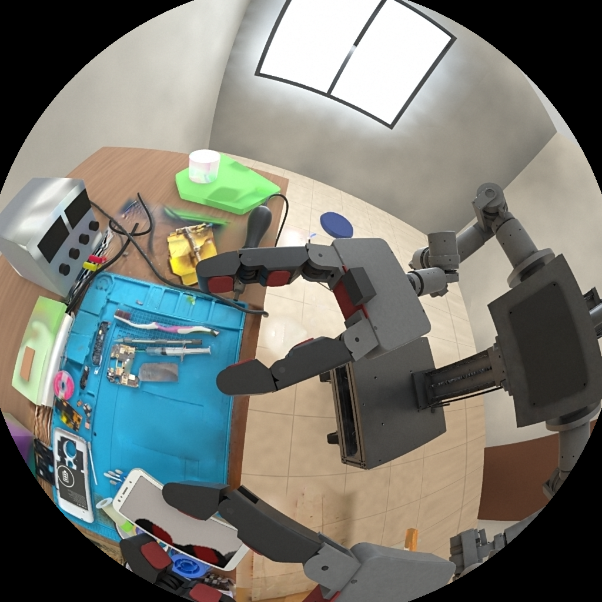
[request] Need depth of the phone motherboard at (x=121, y=366) from the camera.
[reply] The phone motherboard at (x=121, y=366) sits about 9.6 inches away.
[request] Tell me how far it is between the spot at pixel (x=483, y=233) and the spot at pixel (x=520, y=280).
[reply] Just about 8.1 inches.
[request] The green tray at (x=241, y=195) vs the grey power supply at (x=68, y=221): how much deeper into the scene is the first?
[reply] 11.3 inches, approximately.
[request] Need to know if the clear syringe at (x=175, y=350) is further from the camera than the spot at pixel (x=206, y=311). Write 1 for yes and 0 for no.
[reply] 0
[request] Seen from the camera, which is farther off, the pale green box at (x=53, y=318) or the spot at pixel (x=520, y=280)?
[reply] Probably the spot at pixel (x=520, y=280).
